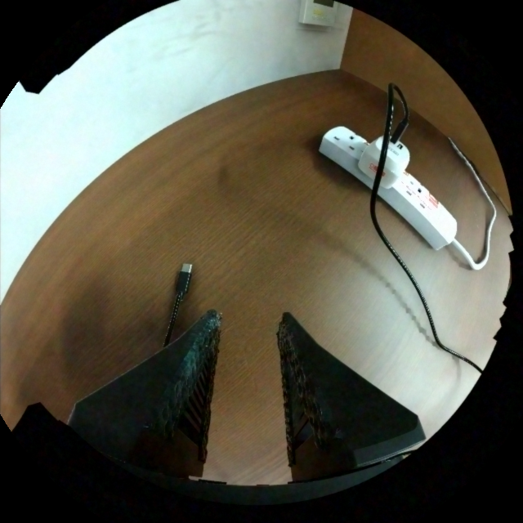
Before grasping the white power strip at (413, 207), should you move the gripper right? yep
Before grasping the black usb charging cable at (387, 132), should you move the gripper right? yep
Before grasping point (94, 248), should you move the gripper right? nope
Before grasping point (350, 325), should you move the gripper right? yep
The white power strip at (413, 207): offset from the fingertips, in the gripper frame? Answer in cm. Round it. You'd move 18 cm right, 4 cm up and 12 cm forward.
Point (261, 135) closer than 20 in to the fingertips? yep
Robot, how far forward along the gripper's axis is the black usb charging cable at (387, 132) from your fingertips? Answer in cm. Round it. It's 5 cm.
